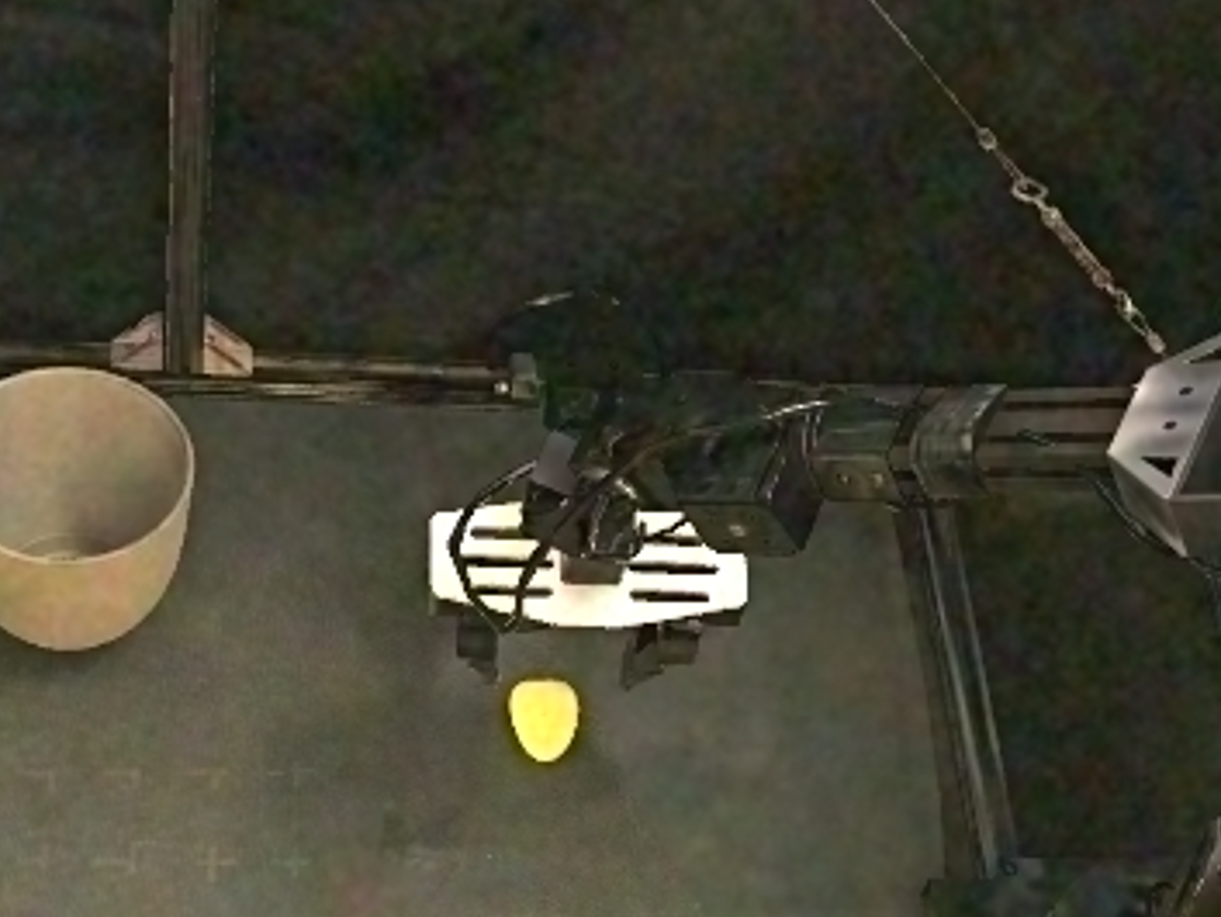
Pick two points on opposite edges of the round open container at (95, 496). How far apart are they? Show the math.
Physical size ≈ 14.3 cm
Edge pixels: (63, 366), (63, 649)
Size in the image = 649 − 366 = 283 px
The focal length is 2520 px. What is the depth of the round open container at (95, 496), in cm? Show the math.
Distance from the camera = focal length × physical size / size in the image = 2520 × 14.3 / 283 = 127.3 cm
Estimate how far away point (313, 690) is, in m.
1.32
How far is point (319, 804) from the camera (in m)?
1.28
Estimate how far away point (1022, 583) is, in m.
1.45
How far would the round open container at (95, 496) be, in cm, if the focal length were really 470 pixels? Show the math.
Distance from the camera = focal length × physical size / size in the image = 470 × 14.3 / 283 = 23.7 cm
